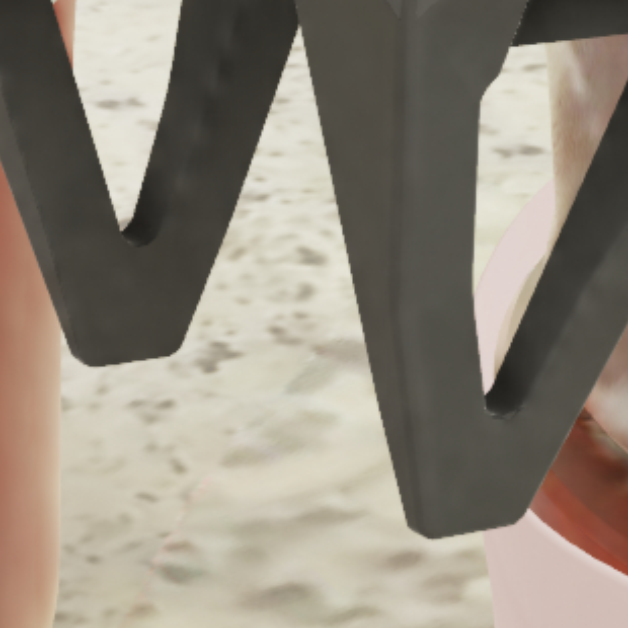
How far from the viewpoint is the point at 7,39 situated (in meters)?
0.59

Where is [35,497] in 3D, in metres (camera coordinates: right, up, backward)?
(-0.040, -0.027, -0.735)

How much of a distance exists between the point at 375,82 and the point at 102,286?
0.308ft

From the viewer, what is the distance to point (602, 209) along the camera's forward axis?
1.816ft

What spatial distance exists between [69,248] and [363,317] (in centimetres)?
6.6

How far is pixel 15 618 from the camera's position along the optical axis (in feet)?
2.40

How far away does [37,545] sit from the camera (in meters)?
0.74

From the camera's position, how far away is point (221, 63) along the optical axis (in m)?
0.61

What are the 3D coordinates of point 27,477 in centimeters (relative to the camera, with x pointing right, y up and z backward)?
(-4.1, -2.3, -72.8)

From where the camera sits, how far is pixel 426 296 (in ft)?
1.76

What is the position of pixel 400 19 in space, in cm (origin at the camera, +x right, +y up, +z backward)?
(0.9, 3.1, -53.3)

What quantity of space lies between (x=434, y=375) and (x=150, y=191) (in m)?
0.08

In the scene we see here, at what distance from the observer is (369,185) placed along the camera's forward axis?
52.8 cm

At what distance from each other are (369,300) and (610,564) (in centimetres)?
10.1

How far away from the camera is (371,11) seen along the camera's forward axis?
0.51 m

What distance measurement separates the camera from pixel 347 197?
53.3cm
